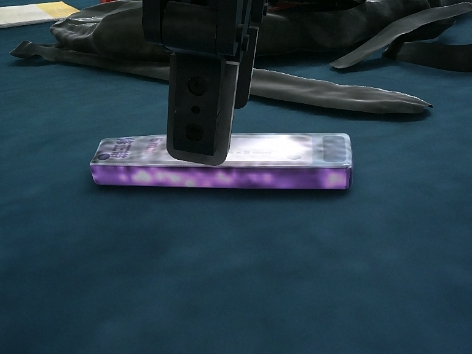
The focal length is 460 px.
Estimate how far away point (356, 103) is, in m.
0.253
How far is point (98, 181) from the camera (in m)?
0.199
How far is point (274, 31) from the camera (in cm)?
34.8
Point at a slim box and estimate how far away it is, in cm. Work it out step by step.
Pixel: (328, 151)
Edges: (91, 161), (353, 161)
Size in the image = 353 - 91 = 262 px
Physical size ≈ 10.9 cm
Depth = focal length · physical size / size in the image = 460 · 10.9 / 262 = 19.1 cm
